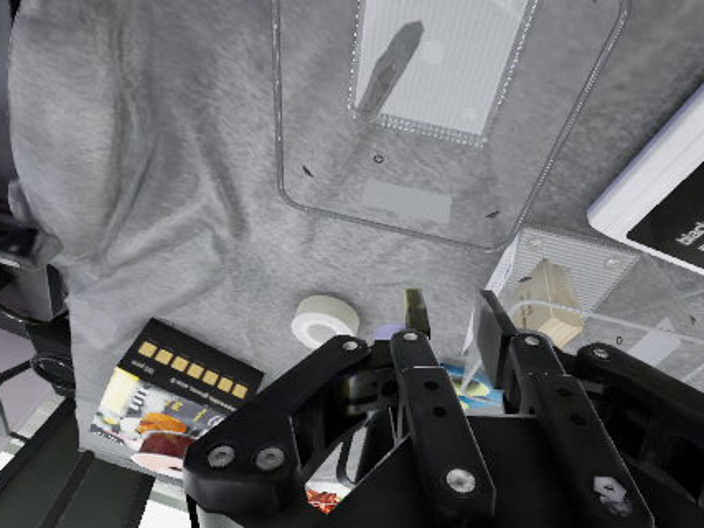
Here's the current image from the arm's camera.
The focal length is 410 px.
the point at column 355, row 390 depth: 118 millimeters.
deeper object, the point at column 116, row 147 vs the point at column 645, row 375: The point at column 116, row 147.
the point at column 327, row 315 z distance from camera: 324 millimeters.
sensor-to-point at column 0, row 429 distance: 1274 millimeters.
the point at column 574, row 225 depth value: 239 millimeters.
